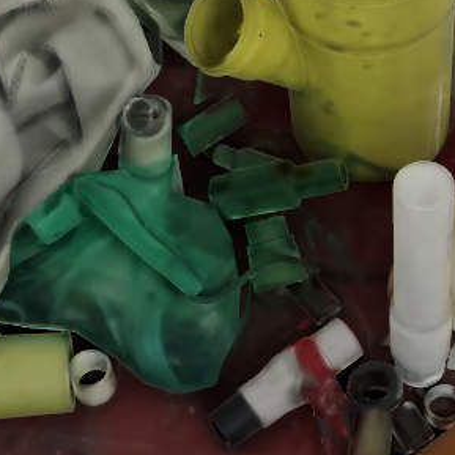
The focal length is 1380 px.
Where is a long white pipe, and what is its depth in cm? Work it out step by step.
Pixel: (422, 366)
Edges: (393, 273), (449, 274)
Apparent span = sqrt((449 - 393)**2 + (274 - 273)**2) = 56 px
True span ~ 3.1 cm
Distance = focal length * true span / apparent span = 1380 * 3.1 / 56 = 76.4 cm
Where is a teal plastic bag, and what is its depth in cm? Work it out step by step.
Pixel: (106, 277)
Edges: (41, 202), (228, 351)
Apparent span = sqrt((228 - 41)**2 + (351 - 202)**2) = 239 px
True span ~ 14.3 cm
Distance = focal length * true span / apparent span = 1380 * 14.3 / 239 = 82.6 cm
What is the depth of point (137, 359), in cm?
83.9
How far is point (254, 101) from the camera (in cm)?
98.3
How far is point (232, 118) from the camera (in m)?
0.938
